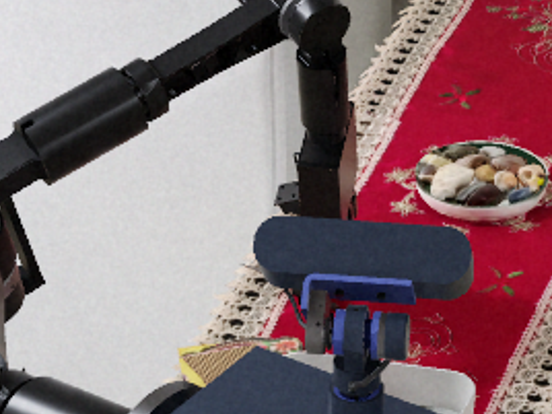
The spot at [501, 77] lies at a distance from the white bowl located at [483, 215] of about 0.34 metres.
In this image, the depth of the white bowl located at [483, 215] is roughly 2.83 metres.
The distance from the camera to the spot at [365, 229] is 1.90 metres.
Looking through the camera, the spot at [501, 77] is about 3.13 metres away.
Comparing the spot at [548, 320] with the spot at [272, 252], the nearer to the camera is the spot at [272, 252].
The distance from the camera to the spot at [239, 345] is 2.64 metres.
